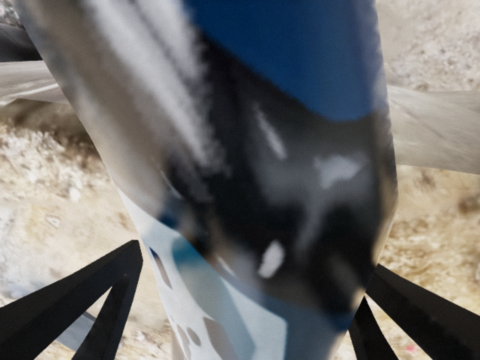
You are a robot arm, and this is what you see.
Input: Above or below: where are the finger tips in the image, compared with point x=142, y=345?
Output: above
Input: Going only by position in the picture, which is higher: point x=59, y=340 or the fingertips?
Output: the fingertips
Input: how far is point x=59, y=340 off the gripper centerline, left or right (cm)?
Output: left by 17 centimetres
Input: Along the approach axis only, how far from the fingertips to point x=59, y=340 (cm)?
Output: 5 centimetres
